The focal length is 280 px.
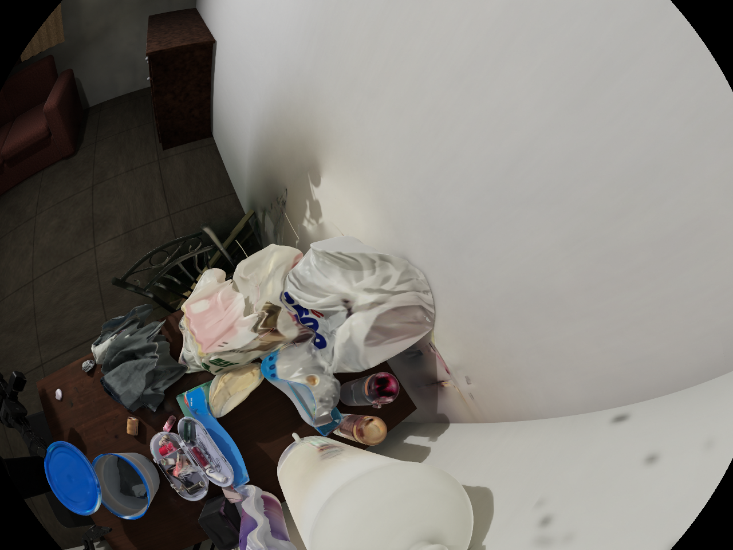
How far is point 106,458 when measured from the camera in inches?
14.94

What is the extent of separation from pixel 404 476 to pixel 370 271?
0.44 meters

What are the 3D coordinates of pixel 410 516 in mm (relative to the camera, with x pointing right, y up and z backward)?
(48, -261, -224)

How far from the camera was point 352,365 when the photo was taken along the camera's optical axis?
619 millimetres

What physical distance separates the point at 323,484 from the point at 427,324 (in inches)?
17.06

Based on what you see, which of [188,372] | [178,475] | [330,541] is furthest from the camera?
[188,372]

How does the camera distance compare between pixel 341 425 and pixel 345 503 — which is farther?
pixel 341 425

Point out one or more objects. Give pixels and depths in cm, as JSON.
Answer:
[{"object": "white grocery bag", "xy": [216, 311], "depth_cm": 62.5}, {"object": "brown bottle", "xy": [349, 423], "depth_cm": 58.1}, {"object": "grey bottle", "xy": [354, 395], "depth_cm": 65.3}]

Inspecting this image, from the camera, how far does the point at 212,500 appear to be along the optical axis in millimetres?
491

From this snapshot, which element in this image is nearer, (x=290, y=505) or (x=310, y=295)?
(x=290, y=505)

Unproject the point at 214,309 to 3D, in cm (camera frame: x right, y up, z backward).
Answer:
(-37.7, -8.4, -62.7)

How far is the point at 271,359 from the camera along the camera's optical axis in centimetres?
64.2

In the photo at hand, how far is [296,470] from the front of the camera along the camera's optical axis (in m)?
0.43

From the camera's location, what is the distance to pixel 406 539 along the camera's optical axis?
205 millimetres

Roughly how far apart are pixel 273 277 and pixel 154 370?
421mm

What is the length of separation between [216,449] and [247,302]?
1.279 feet

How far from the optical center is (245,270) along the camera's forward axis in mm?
691

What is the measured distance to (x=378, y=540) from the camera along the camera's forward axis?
0.20m
